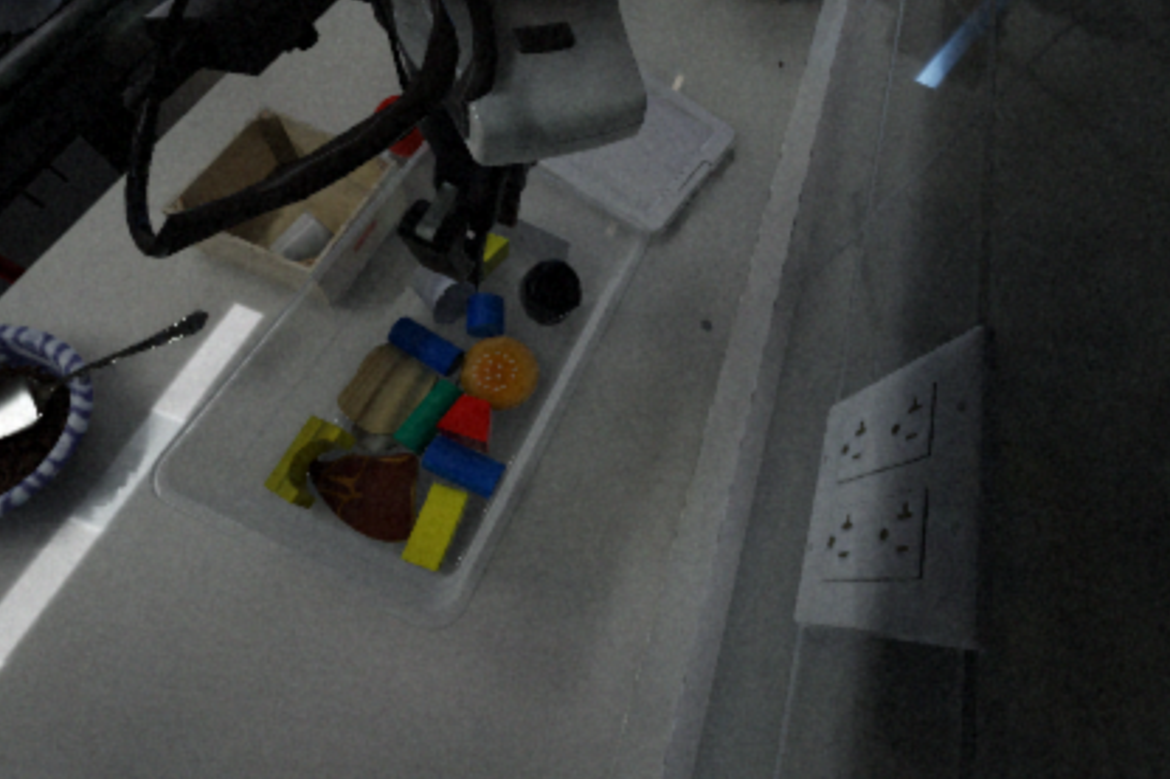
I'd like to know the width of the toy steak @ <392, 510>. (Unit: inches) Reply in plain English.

Just about 2.8 inches.

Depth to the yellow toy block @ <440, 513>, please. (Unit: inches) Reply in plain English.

16.6 inches or so.

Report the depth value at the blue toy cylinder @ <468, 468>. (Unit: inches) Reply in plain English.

Approximately 16.8 inches.

